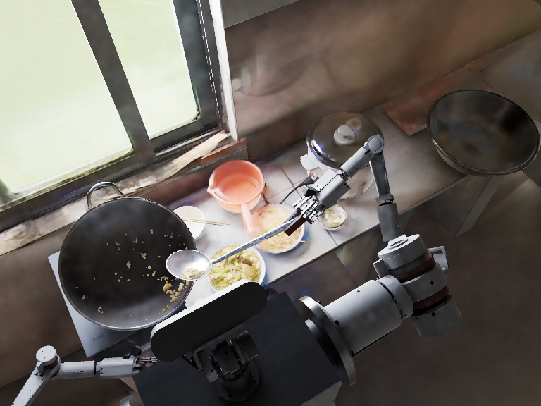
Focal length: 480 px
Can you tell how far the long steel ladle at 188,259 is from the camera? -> 1.26 m
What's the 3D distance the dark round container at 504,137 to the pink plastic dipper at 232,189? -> 1.02 m
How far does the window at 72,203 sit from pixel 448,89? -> 1.45 m
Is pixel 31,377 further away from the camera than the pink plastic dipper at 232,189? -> no
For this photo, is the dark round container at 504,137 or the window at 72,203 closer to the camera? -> the window
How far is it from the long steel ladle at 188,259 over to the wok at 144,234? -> 0.20 m
